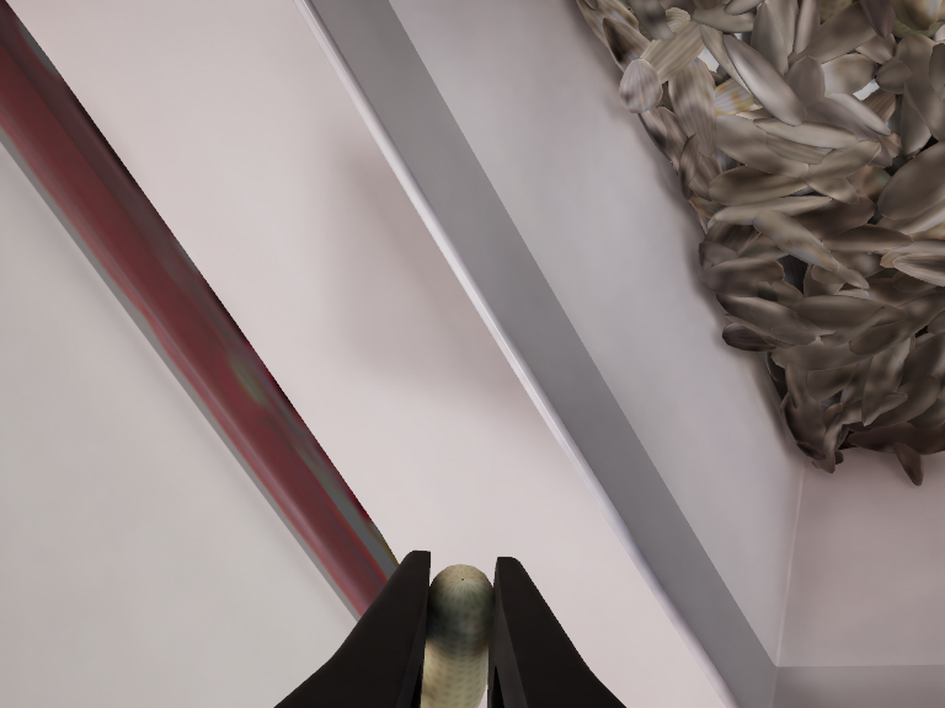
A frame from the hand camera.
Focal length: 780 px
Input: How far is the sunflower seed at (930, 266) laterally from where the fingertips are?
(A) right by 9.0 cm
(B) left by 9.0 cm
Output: (A) right by 9.0 cm
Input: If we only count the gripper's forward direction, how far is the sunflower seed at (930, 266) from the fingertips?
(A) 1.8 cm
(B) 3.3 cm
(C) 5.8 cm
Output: (C) 5.8 cm
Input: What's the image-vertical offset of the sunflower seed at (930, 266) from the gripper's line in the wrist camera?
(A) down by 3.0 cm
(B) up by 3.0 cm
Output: (B) up by 3.0 cm
